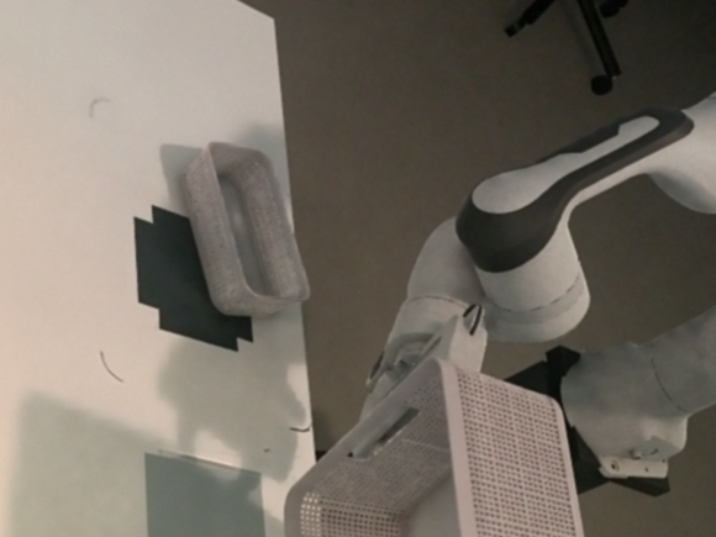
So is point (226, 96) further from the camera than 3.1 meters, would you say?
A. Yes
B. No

B

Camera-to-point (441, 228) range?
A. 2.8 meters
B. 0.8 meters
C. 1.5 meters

C

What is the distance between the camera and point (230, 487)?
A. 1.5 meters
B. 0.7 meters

A

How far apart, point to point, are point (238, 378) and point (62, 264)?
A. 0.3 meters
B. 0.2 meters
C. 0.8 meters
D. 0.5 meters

B

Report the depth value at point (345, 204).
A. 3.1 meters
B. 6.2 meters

A

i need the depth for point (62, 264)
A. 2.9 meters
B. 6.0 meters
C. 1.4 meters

C

